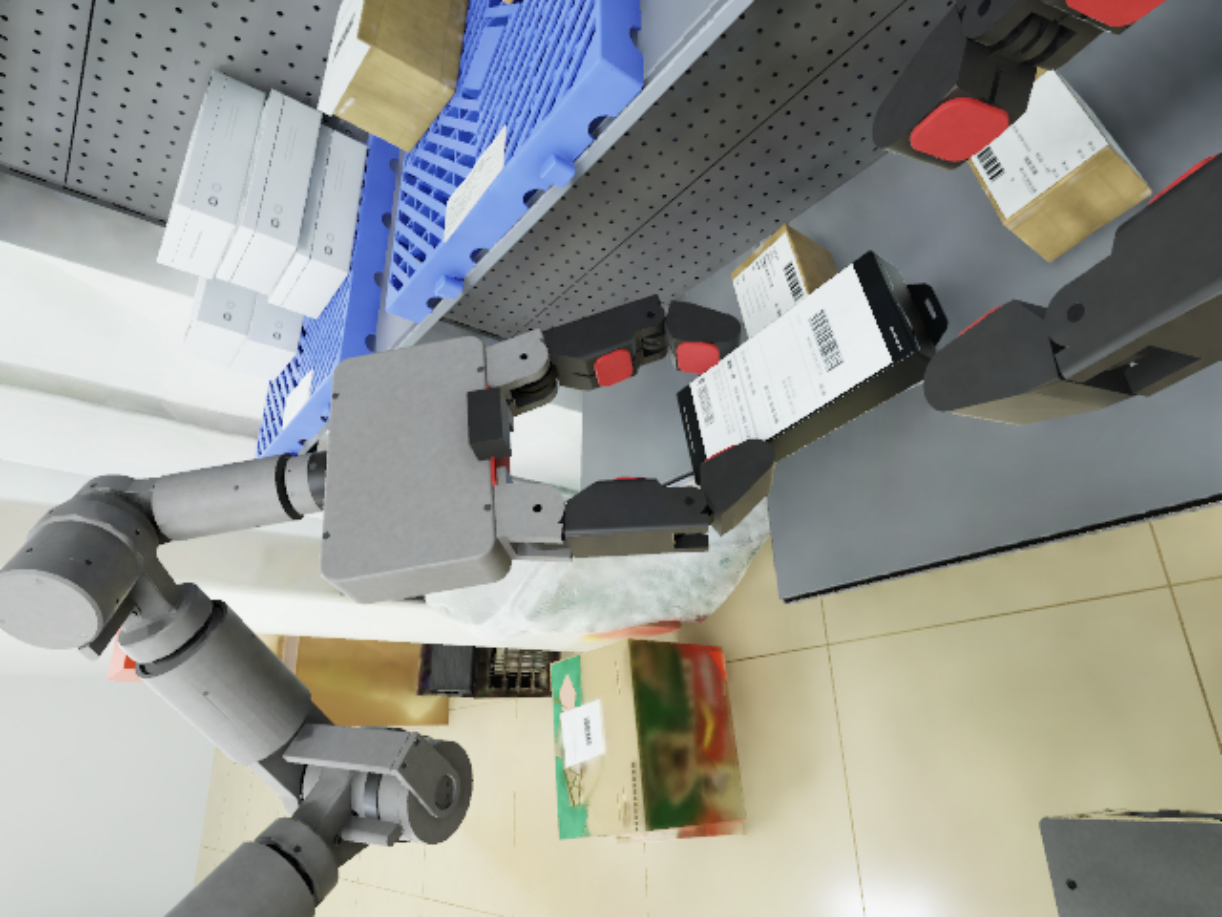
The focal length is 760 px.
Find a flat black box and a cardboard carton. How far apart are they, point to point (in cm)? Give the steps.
Flat black box: pixel (865, 335), depth ≈ 45.0 cm
Cardboard carton: pixel (644, 703), depth ≈ 153.3 cm
Gap across the image ≈ 57.2 cm
Depth gap = 153.3 - 45.0 = 108.3 cm
Distance = √(gap across the image² + depth gap²) = √(57.2² + 108.3²) = 122.5 cm
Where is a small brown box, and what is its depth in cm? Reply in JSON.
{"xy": [369, 56], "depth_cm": 58.2}
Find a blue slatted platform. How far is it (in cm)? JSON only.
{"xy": [478, 190], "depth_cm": 51.3}
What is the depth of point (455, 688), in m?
2.237
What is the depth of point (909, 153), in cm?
33.4
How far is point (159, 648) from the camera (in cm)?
52.1
